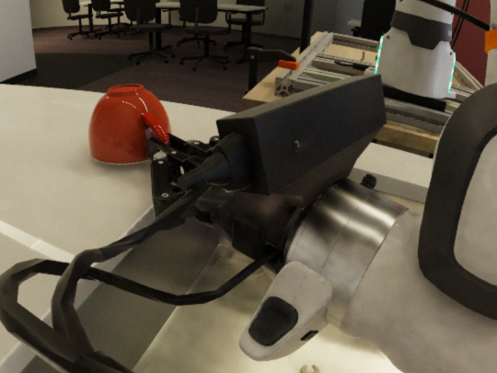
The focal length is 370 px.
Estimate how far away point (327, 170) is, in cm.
19.6
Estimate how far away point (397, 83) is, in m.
0.570
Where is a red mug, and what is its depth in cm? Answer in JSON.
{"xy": [132, 111], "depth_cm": 33.3}
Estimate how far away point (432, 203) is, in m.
0.151
